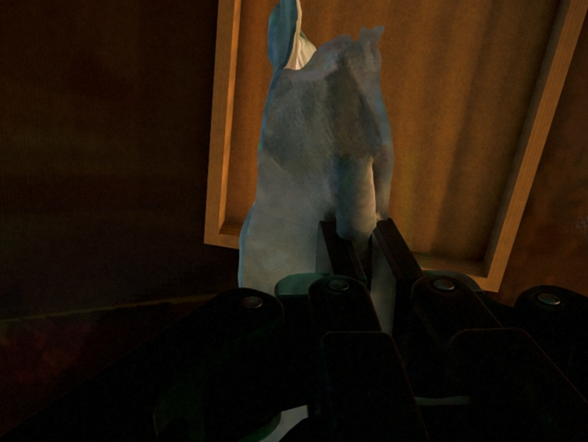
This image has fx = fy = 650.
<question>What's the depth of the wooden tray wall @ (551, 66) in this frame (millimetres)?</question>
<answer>313 millimetres</answer>
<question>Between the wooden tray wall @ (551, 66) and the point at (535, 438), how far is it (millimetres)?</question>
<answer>267 millimetres</answer>
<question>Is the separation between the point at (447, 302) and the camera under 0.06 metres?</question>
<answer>no</answer>
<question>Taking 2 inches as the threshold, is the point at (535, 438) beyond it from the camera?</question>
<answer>yes</answer>
